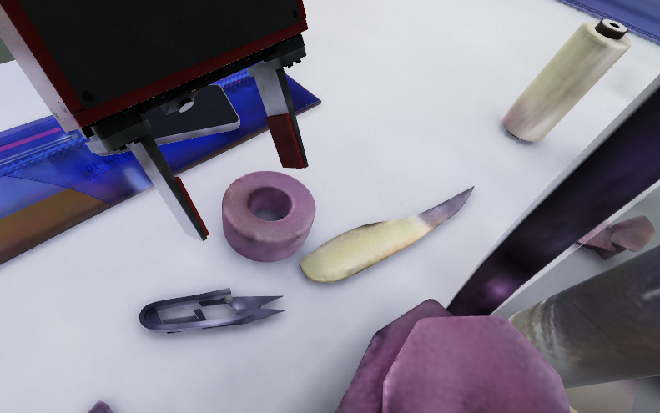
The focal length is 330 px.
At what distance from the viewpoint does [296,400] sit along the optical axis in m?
0.220

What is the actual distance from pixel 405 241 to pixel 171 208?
21.9 centimetres

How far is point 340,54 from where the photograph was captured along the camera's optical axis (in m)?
0.538

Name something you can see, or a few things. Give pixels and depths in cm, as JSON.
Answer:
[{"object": "thread snips", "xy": [244, 317], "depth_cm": 23.7}, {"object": "pink tape roll", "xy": [300, 214], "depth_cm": 28.6}, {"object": "cream thread cone", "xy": [592, 50], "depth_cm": 41.8}]

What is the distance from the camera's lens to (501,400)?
160 millimetres

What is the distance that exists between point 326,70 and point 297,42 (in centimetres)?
28.0

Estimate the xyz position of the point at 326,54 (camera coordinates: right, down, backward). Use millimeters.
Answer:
(-16, -215, -529)

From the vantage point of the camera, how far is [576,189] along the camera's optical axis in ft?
0.454

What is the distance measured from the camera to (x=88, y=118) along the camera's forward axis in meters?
0.140

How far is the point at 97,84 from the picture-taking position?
142mm

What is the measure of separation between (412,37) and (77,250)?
23.32 inches

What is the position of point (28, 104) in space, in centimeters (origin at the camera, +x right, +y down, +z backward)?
(-33.0, -10.9, -32.6)

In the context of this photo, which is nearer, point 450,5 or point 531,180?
point 531,180

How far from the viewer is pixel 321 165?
379 millimetres

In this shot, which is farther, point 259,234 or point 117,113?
point 259,234

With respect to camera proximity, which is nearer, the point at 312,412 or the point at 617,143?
the point at 617,143

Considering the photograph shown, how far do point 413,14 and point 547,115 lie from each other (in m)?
0.337

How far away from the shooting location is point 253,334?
0.789ft
